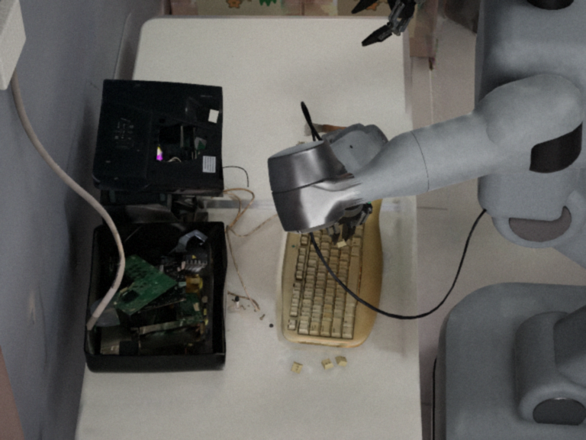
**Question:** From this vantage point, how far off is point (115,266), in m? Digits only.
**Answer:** 2.45

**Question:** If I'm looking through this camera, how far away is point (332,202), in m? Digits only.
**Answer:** 1.82

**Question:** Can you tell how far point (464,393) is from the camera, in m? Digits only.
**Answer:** 2.63

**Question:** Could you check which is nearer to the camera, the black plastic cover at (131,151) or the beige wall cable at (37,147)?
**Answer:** beige wall cable

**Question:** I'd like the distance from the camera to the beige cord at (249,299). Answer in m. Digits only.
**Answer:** 2.42

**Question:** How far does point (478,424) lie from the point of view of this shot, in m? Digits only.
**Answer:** 2.57

